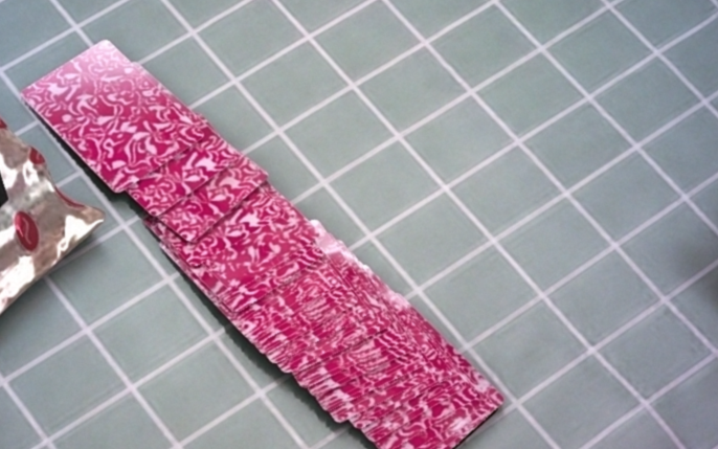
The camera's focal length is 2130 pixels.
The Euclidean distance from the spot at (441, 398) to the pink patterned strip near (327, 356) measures 6 centimeters.
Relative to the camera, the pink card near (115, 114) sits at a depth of 109 centimeters.
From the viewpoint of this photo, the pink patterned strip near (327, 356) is 101 centimeters away.
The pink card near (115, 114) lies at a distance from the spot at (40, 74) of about 5 centimeters.
